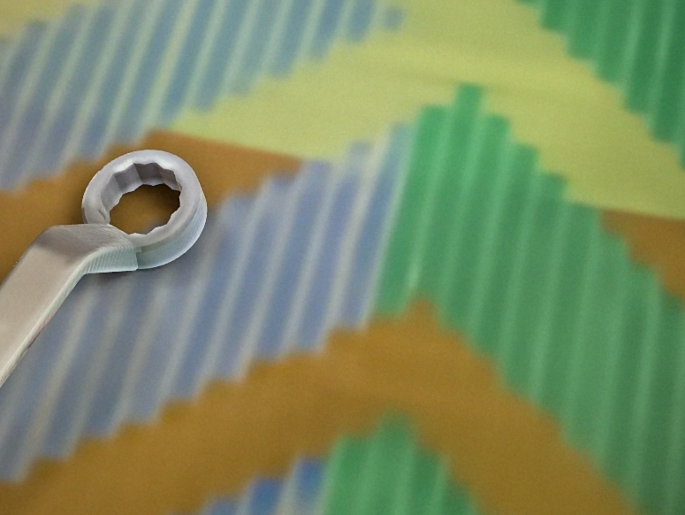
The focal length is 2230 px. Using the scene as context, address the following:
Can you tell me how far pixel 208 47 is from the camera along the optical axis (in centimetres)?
62.4

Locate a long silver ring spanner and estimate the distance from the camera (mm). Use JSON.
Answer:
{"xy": [72, 254], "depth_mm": 543}

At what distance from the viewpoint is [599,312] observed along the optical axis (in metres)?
0.568

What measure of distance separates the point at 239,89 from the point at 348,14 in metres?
0.041

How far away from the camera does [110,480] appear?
1.771ft

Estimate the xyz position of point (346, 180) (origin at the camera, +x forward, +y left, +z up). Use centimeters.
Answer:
(59.6, -0.1, 2.1)

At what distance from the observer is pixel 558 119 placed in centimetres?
60.7

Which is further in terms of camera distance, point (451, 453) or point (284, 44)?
point (284, 44)

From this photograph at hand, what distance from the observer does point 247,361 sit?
1.841ft

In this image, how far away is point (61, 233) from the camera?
1.800ft

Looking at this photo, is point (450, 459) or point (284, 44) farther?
point (284, 44)

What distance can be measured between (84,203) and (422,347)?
0.315ft

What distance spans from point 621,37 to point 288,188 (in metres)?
0.106

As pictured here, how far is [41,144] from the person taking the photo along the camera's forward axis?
603mm

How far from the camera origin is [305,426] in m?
0.550

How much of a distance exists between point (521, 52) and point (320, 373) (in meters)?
0.120

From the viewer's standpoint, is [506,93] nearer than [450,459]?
No

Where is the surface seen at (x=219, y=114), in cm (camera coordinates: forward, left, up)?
(60.9, 3.4, 3.9)
